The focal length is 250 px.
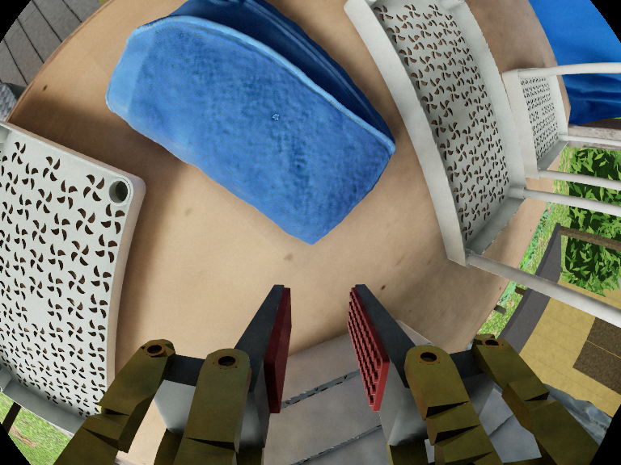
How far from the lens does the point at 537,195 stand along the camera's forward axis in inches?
8.86

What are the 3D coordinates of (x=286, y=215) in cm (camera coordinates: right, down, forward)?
(-1.4, -1.0, 15.1)

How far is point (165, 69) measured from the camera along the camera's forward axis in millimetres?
92

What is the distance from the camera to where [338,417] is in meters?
0.13

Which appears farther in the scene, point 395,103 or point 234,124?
point 395,103

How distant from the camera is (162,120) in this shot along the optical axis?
109mm

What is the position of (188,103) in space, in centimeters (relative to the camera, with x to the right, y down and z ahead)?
(-6.2, -6.5, 10.5)

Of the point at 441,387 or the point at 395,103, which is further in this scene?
the point at 395,103

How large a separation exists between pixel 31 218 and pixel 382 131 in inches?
10.46

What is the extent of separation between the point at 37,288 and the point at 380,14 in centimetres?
37.6

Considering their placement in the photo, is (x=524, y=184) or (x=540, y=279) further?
(x=524, y=184)

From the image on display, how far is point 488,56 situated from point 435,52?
87 millimetres

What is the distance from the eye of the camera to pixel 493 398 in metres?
0.11

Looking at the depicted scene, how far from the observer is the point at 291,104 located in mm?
118

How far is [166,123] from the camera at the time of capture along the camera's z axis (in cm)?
11.0

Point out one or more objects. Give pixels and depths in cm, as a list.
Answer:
- blue folded towel (269, 141): 12.4 cm
- white tube (544, 288): 13.6 cm
- white shelf panel (130, 199): 11.4 cm

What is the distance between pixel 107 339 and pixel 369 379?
0.551ft

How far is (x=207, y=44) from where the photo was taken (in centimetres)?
9.1
